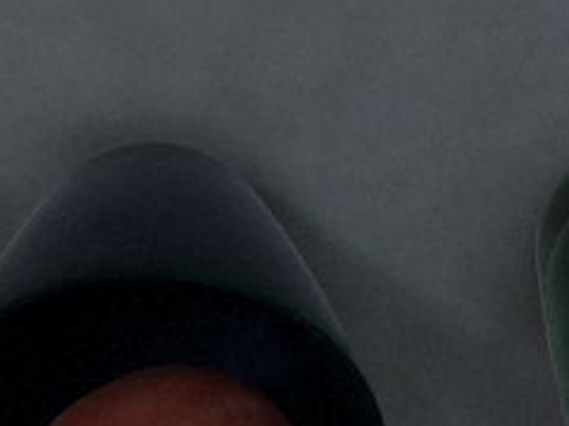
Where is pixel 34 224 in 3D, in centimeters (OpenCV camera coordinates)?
(-4.4, 0.2, 17.5)

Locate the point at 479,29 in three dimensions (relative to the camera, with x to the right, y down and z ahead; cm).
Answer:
(3.9, -3.7, 21.6)

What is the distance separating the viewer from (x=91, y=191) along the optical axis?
0.586 ft

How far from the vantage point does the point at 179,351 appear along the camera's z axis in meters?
0.231

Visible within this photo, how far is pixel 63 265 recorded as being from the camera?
14.7cm

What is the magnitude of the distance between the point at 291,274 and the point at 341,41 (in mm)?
69

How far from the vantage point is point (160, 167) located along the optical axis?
0.190 m

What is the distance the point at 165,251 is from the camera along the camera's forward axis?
14.9cm

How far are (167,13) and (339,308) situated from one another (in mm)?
82

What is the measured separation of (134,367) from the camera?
22.8cm

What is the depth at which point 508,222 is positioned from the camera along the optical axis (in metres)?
0.238

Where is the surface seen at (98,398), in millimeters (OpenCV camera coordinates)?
(-27, 27, 145)

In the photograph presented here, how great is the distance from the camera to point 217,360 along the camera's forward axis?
0.229 metres

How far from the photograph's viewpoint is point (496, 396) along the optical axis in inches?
10.26
